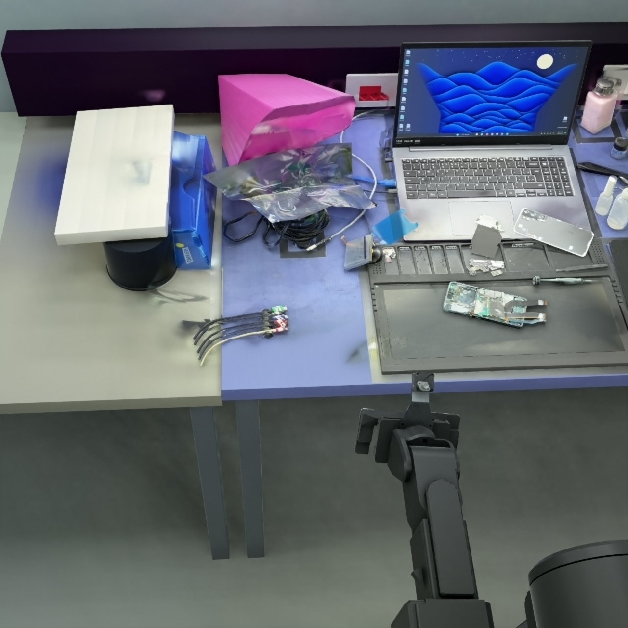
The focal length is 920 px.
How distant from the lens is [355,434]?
7.620 feet

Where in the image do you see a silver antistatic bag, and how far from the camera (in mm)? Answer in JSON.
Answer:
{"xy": [283, 197], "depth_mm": 1686}

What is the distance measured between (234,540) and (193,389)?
2.386ft

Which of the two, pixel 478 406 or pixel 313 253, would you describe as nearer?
pixel 313 253

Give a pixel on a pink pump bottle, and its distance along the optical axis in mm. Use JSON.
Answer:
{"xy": [601, 110], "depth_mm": 1899}

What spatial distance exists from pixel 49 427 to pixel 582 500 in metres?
1.332

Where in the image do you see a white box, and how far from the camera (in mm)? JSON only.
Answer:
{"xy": [136, 140], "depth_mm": 1739}

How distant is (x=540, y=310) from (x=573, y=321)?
5.9cm

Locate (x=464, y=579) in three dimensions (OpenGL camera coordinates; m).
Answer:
(0.176, -0.310, -1.071)

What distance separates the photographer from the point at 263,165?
1.713 meters

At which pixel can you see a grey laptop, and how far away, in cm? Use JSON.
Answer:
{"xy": [492, 126], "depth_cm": 182.8}

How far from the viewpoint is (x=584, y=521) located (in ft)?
7.165

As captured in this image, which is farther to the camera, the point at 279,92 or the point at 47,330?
the point at 279,92

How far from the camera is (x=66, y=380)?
153.1 centimetres

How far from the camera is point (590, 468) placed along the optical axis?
227.6 cm

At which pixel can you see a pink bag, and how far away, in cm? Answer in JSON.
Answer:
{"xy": [291, 108], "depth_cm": 167.0}

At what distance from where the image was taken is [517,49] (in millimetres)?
1713

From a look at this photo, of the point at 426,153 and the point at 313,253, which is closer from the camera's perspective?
the point at 313,253

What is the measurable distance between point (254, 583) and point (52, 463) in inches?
23.20

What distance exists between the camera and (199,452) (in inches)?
68.13

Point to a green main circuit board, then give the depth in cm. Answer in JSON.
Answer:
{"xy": [488, 304], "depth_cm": 161.3}

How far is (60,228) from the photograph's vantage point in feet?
5.164

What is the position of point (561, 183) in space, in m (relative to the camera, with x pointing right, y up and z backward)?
(0.488, 0.258, -1.807)
